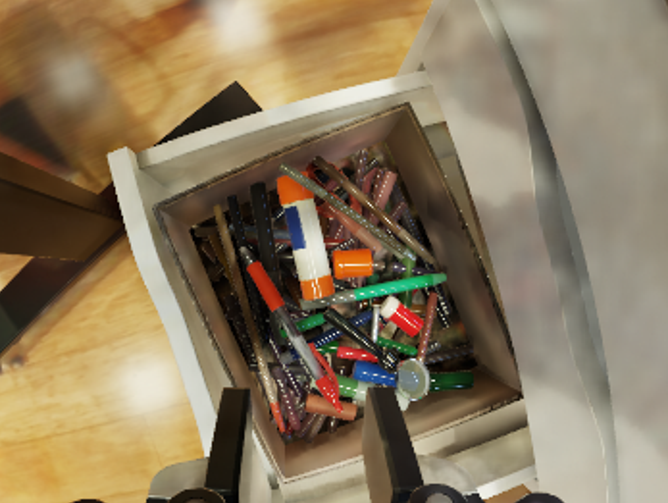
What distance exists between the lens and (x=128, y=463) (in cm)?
73.8

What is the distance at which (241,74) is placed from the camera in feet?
2.577

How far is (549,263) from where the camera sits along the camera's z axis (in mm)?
234

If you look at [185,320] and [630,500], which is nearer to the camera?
[630,500]

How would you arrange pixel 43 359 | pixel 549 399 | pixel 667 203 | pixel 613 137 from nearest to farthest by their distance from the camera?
1. pixel 667 203
2. pixel 613 137
3. pixel 549 399
4. pixel 43 359

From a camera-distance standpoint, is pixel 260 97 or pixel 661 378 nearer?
pixel 661 378

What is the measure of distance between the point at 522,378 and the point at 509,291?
0.205ft

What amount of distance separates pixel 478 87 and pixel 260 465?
14.29 inches

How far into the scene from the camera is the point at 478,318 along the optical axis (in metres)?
0.373

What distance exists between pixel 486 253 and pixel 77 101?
72.4 centimetres

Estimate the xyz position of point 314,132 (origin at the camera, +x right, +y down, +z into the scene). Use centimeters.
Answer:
(-1.4, -9.3, 37.2)

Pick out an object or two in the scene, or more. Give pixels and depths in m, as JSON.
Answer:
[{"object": "red pen", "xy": [253, 264], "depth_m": 0.357}, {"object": "green pen", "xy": [359, 295], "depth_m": 0.372}, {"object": "black marker", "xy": [260, 193], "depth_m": 0.366}, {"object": "glue stick", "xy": [301, 230], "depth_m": 0.352}]

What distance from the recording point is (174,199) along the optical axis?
1.029 feet

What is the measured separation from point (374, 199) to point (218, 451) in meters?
0.315

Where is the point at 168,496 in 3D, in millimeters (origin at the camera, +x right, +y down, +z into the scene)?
(-32, 48, 83)

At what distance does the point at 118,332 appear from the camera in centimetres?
74.9

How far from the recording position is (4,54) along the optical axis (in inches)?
29.50

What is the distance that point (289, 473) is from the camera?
12.88 inches
